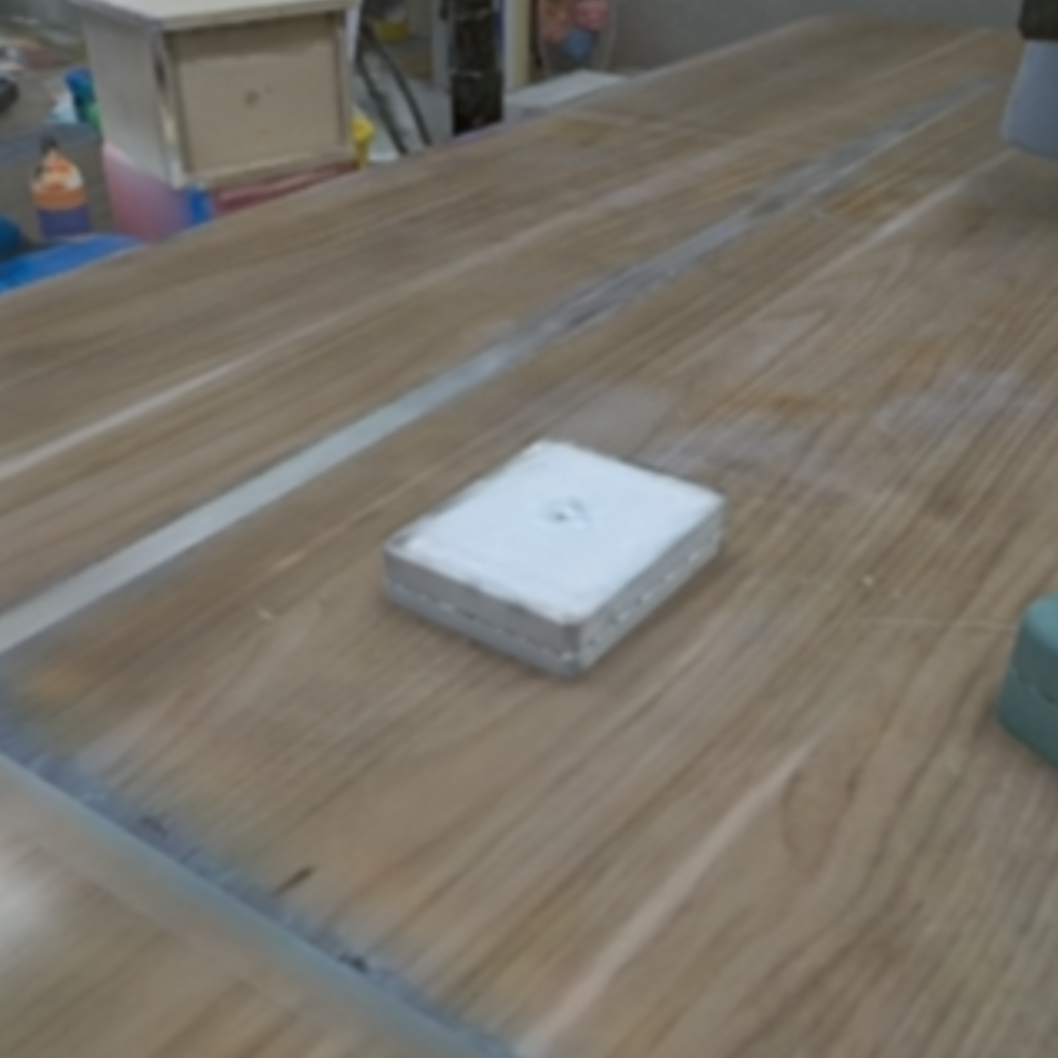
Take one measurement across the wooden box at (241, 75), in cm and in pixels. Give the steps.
Physical size ≈ 19.1 cm
Edge pixels: (93, 91), (348, 64)
Size in the image = sqrt((348 - 93)^2 + (91 - 64)^2) = 256 px
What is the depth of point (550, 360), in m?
0.606
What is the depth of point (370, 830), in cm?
35.0
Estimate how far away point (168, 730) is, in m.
0.385
